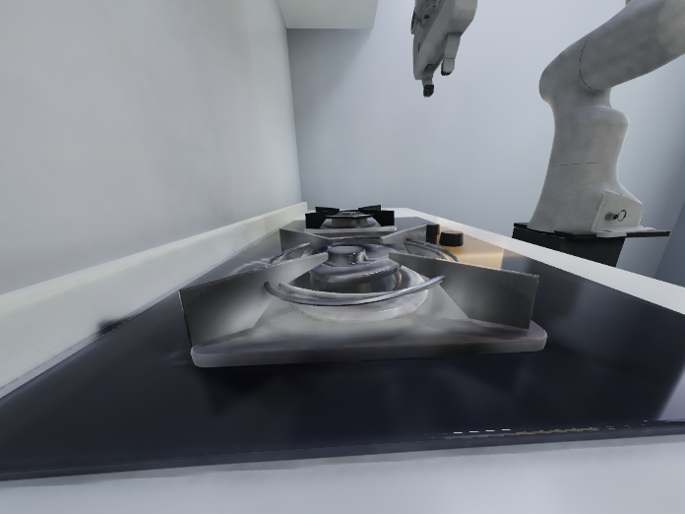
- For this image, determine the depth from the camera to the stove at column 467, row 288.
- ~154 mm.
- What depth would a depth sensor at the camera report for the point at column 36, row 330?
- ~156 mm.
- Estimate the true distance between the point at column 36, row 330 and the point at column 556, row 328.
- ~343 mm.
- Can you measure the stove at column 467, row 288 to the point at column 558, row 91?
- ~613 mm.
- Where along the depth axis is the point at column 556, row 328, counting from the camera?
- ~148 mm.
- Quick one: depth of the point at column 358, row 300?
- ~131 mm.
